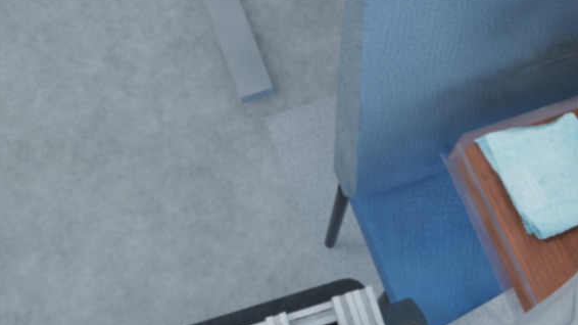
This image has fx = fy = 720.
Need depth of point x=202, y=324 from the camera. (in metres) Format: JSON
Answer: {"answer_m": 0.709}
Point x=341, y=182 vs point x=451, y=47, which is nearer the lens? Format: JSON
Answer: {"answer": "point x=451, y=47"}
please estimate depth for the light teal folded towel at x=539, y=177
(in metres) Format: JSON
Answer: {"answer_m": 0.712}
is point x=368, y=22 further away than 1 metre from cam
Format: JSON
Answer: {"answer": false}
